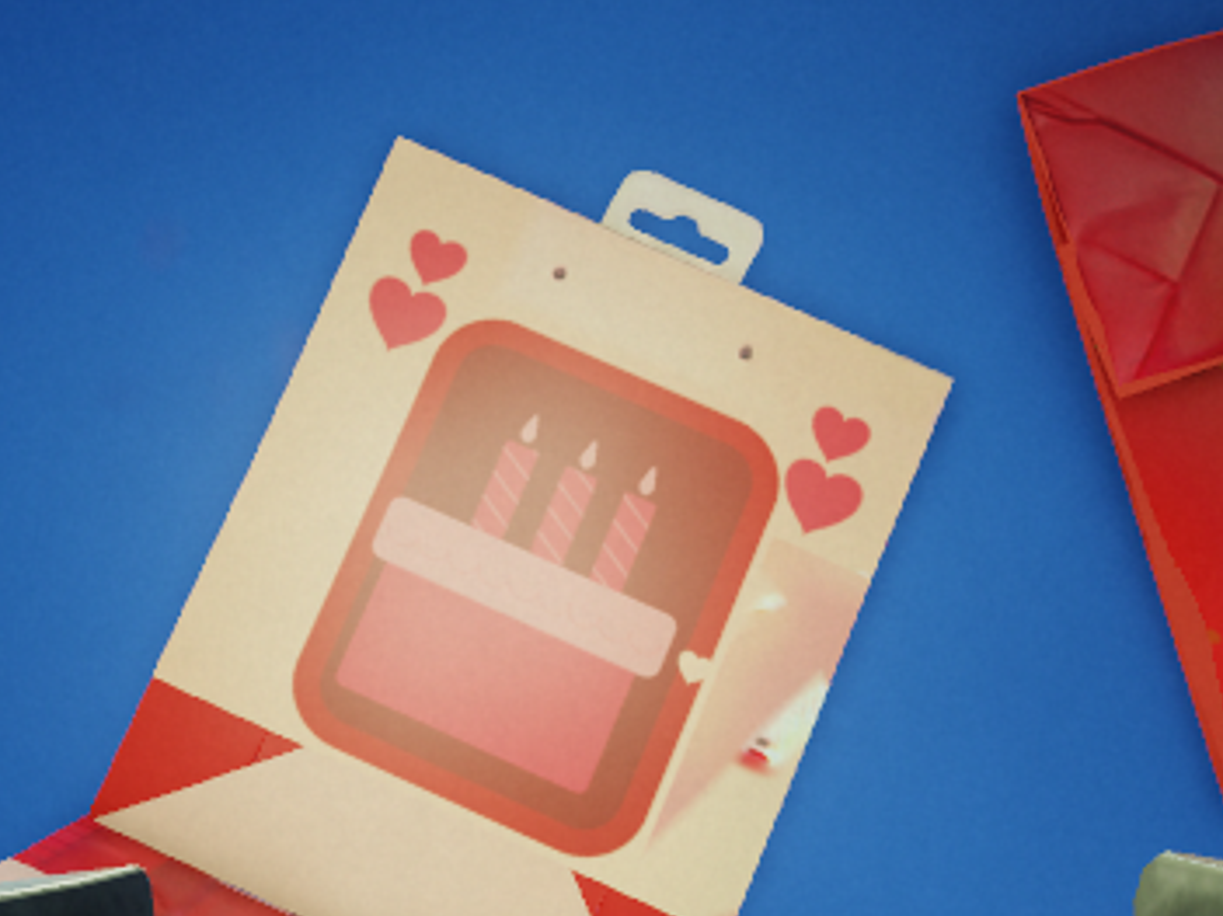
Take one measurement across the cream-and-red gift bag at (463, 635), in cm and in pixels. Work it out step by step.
Real size: about 19.2 cm
Edges: (227, 517), (783, 795)
Size in pixels = sqrt((783 - 227)^2 + (795 - 517)^2) = 622 px
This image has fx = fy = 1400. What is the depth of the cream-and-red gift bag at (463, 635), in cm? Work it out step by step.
Distance from the camera = focal length * real size / size in pixels = 1400 * 19.2 / 622 = 43.2 cm
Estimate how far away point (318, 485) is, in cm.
43.5
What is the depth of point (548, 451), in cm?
43.6
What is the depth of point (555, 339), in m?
0.438
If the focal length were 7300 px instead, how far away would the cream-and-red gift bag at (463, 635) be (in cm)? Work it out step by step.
Distance from the camera = focal length * real size / size in pixels = 7300 * 19.2 / 622 = 225.3 cm
